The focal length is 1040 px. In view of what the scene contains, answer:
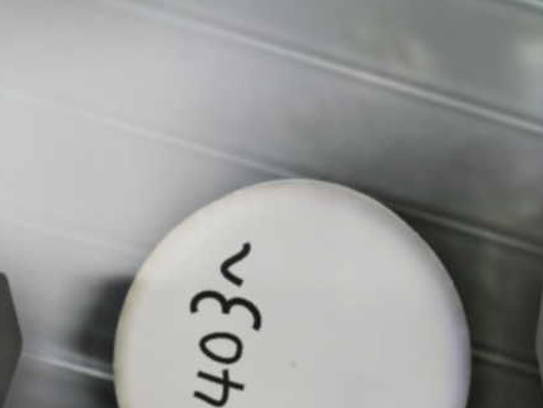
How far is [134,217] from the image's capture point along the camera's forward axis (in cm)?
13.7

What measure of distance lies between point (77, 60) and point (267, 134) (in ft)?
0.087

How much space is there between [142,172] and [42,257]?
17 mm

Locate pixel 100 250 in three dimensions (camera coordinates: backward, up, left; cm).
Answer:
(-13.7, -0.6, 2.2)

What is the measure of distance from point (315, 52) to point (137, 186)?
2.9 centimetres

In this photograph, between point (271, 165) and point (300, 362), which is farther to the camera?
point (271, 165)

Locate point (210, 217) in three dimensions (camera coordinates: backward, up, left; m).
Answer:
(-0.112, -0.001, 0.007)

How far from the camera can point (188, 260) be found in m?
0.112

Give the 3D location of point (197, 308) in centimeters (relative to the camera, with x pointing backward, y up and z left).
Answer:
(-11.2, -1.1, 0.8)

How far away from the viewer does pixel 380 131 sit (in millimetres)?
136

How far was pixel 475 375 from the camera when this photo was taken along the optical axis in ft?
0.444

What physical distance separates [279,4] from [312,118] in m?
0.016

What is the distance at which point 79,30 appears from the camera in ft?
0.451

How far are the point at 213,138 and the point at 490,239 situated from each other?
0.039 meters

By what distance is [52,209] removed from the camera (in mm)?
138

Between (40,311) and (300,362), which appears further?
(40,311)

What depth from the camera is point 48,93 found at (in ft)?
0.452

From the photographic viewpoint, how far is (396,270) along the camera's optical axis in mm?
111

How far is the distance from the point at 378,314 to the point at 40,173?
0.052m

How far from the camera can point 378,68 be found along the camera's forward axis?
5.35 inches
